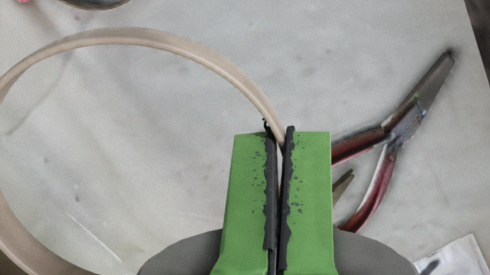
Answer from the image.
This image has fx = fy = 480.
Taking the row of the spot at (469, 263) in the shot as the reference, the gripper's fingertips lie above it.
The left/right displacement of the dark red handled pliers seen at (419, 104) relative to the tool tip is 6.7 cm right.
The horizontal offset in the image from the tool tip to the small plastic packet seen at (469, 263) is 11.6 cm right.
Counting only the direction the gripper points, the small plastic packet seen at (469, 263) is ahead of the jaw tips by 13.9 cm.
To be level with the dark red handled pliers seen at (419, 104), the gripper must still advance 14.3 cm.
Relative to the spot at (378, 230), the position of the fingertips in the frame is higher.
